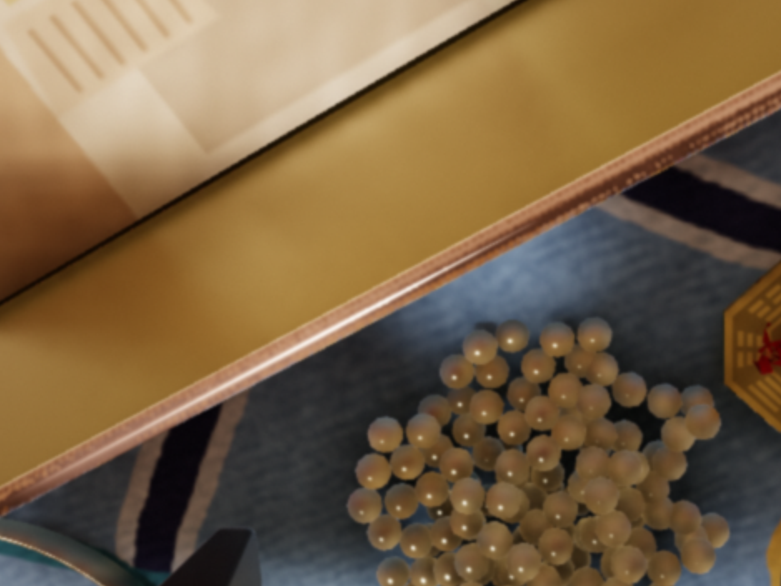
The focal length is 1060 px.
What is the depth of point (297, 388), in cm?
13.6
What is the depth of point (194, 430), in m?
0.139
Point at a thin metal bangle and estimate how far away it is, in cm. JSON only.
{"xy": [60, 548], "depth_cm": 14.4}
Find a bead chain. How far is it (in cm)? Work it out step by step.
Pixel: (633, 548)
Edges: (356, 466), (685, 466)
Apparent span = 685 − 356 = 329 px
Real span ≈ 4.1 cm
Depth = focal length × real span ÷ apparent span = 1060 × 4.1 ÷ 329 = 13.2 cm
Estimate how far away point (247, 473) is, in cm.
14.1
